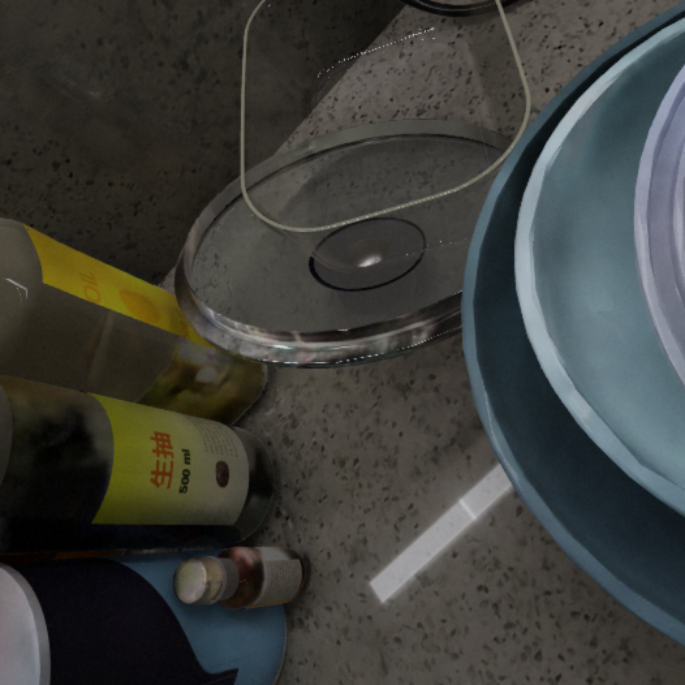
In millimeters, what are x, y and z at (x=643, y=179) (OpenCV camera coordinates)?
(77, -42, 149)

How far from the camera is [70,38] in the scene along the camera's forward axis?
30.1cm

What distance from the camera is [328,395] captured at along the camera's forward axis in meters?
0.340

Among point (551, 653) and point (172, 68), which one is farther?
point (172, 68)

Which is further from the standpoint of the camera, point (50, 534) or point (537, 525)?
point (537, 525)

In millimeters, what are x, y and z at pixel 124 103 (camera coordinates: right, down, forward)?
(-122, -134, 337)

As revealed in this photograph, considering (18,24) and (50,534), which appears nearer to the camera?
(50,534)

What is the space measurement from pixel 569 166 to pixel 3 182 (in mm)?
296

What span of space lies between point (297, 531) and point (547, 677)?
140 millimetres

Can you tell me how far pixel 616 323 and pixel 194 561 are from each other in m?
0.198

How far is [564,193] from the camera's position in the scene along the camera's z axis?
0.657 feet

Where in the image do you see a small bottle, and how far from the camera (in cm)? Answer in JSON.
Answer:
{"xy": [242, 565], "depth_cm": 27.6}

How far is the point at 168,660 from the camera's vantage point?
0.810ft

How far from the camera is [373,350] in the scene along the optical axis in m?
0.230

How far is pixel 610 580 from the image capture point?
162 millimetres

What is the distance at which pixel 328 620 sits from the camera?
30.4 cm

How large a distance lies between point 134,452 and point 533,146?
0.201 meters

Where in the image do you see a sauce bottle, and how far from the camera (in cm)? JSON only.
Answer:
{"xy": [56, 492], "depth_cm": 22.5}

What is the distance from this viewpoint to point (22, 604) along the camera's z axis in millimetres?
216
